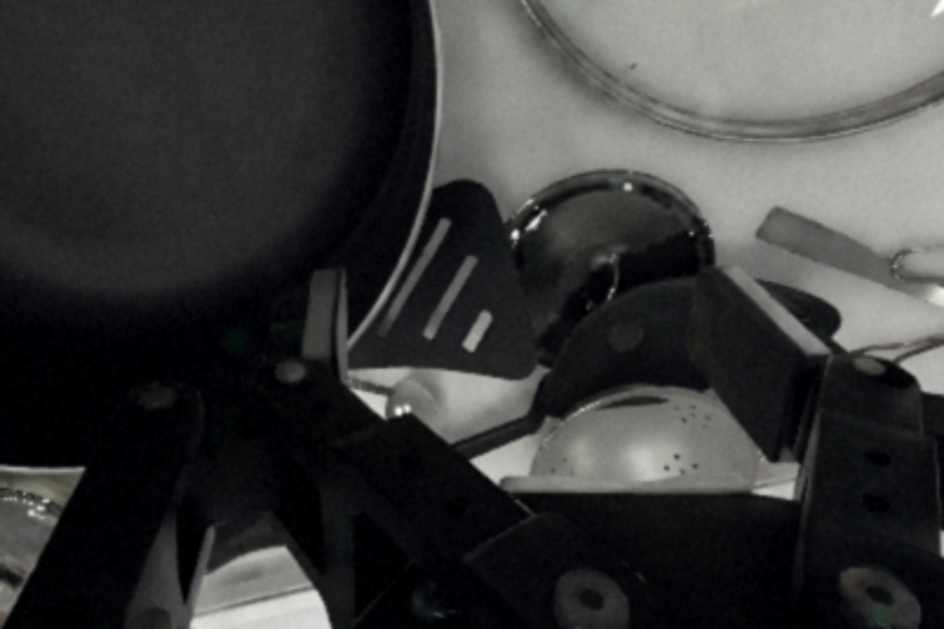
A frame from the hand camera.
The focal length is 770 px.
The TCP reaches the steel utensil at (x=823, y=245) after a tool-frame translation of 16 centimeters to the right, 5 centimeters down and 15 centimeters forward.
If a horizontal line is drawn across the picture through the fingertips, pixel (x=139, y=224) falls above it.
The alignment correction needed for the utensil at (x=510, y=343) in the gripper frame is 2 centimeters to the right and 7 centimeters down.
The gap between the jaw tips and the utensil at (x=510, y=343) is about 13 centimeters.
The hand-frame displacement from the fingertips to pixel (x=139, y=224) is 13 centimeters to the left, 5 centimeters down and 15 centimeters forward.
